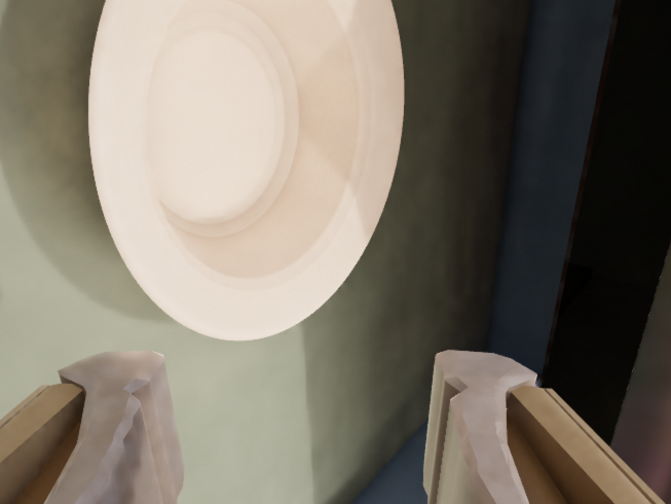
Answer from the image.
### How big is the sideways gap from the hand to the white bowl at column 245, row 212, and which way? Report lengths in inches.
The sideways correction needed to align the end effector with the white bowl is 1.3 inches left.

### Looking down the gripper's axis, how far ahead of the tips is the white bowl? Report lengths in inches.
Moving straight along its axis, the tool tip reaches the level of the white bowl after 6.1 inches.

### Is the tool tip closer to the spot at column 22, row 245 or the spot at column 572, row 34?
Checking the spot at column 22, row 245 against the spot at column 572, row 34, the one nearer my gripper is the spot at column 22, row 245.

